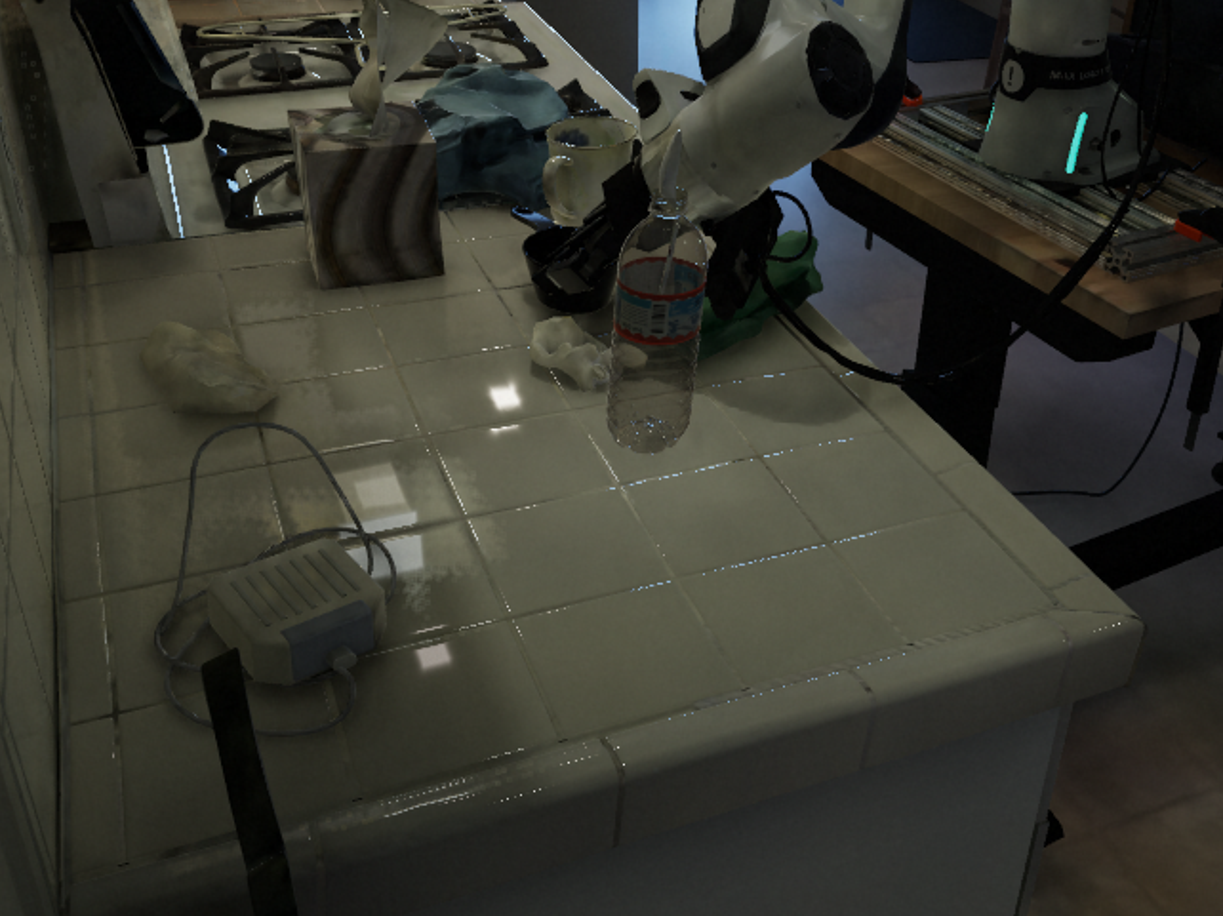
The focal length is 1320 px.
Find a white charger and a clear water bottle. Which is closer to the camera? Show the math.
White charger: at (347, 604), depth ≈ 76.1 cm
Clear water bottle: at (648, 387), depth ≈ 94.7 cm
Compare the depths: 76.1 < 94.7
Closer: white charger
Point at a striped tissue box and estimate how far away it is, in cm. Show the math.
Position in the image: (343, 218)
Edges: (359, 110), (378, 283)
Apparent size = √((378 - 359)² + (283 - 110)²) = 174 px
Physical size ≈ 15.8 cm
Distance = focal length · physical size / apparent size = 1320 · 15.8 / 174 = 119.9 cm
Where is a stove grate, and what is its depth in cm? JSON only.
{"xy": [231, 134], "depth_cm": 147.9}
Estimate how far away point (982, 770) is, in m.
0.90
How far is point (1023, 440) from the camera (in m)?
2.77
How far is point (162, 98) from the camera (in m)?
1.25
